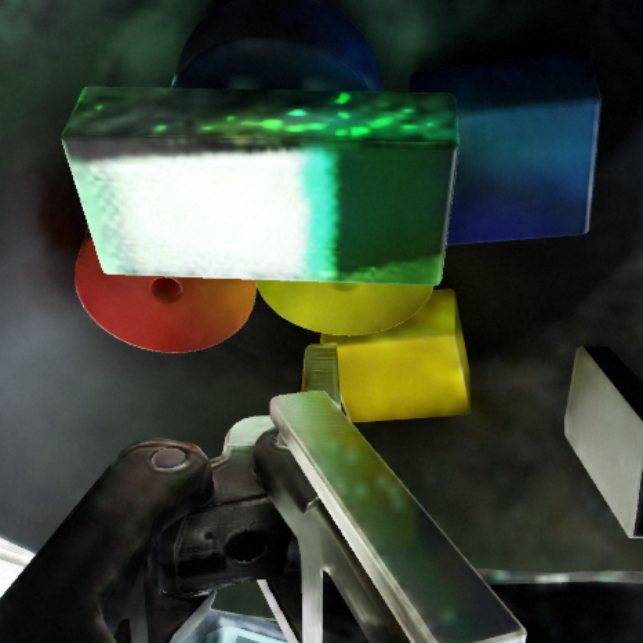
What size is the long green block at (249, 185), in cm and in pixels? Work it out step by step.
Physical size ~ 6.0 cm
Edges: (74, 182), (453, 189)
Size in the image = sqrt((453 - 74)**2 + (189 - 182)**2) = 379 px
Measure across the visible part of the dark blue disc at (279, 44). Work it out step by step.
Physical size ~ 3.1 cm
Edges: (184, 43), (370, 46)
Size in the image = sqrt((370 - 184)**2 + (46 - 43)**2) = 186 px
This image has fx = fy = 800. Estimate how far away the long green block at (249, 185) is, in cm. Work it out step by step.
Distance = focal length * physical size / size in the image = 800 * 6.0 / 379 = 12.7 cm
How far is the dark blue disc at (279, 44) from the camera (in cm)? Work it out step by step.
Distance = focal length * physical size / size in the image = 800 * 3.1 / 186 = 13.3 cm
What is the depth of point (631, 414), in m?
0.137
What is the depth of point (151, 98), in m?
0.125
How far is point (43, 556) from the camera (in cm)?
9.5
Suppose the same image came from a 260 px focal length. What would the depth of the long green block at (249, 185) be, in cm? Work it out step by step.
Distance = focal length * physical size / size in the image = 260 * 6.0 / 379 = 4.1 cm
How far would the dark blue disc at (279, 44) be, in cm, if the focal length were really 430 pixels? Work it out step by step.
Distance = focal length * physical size / size in the image = 430 * 3.1 / 186 = 7.2 cm
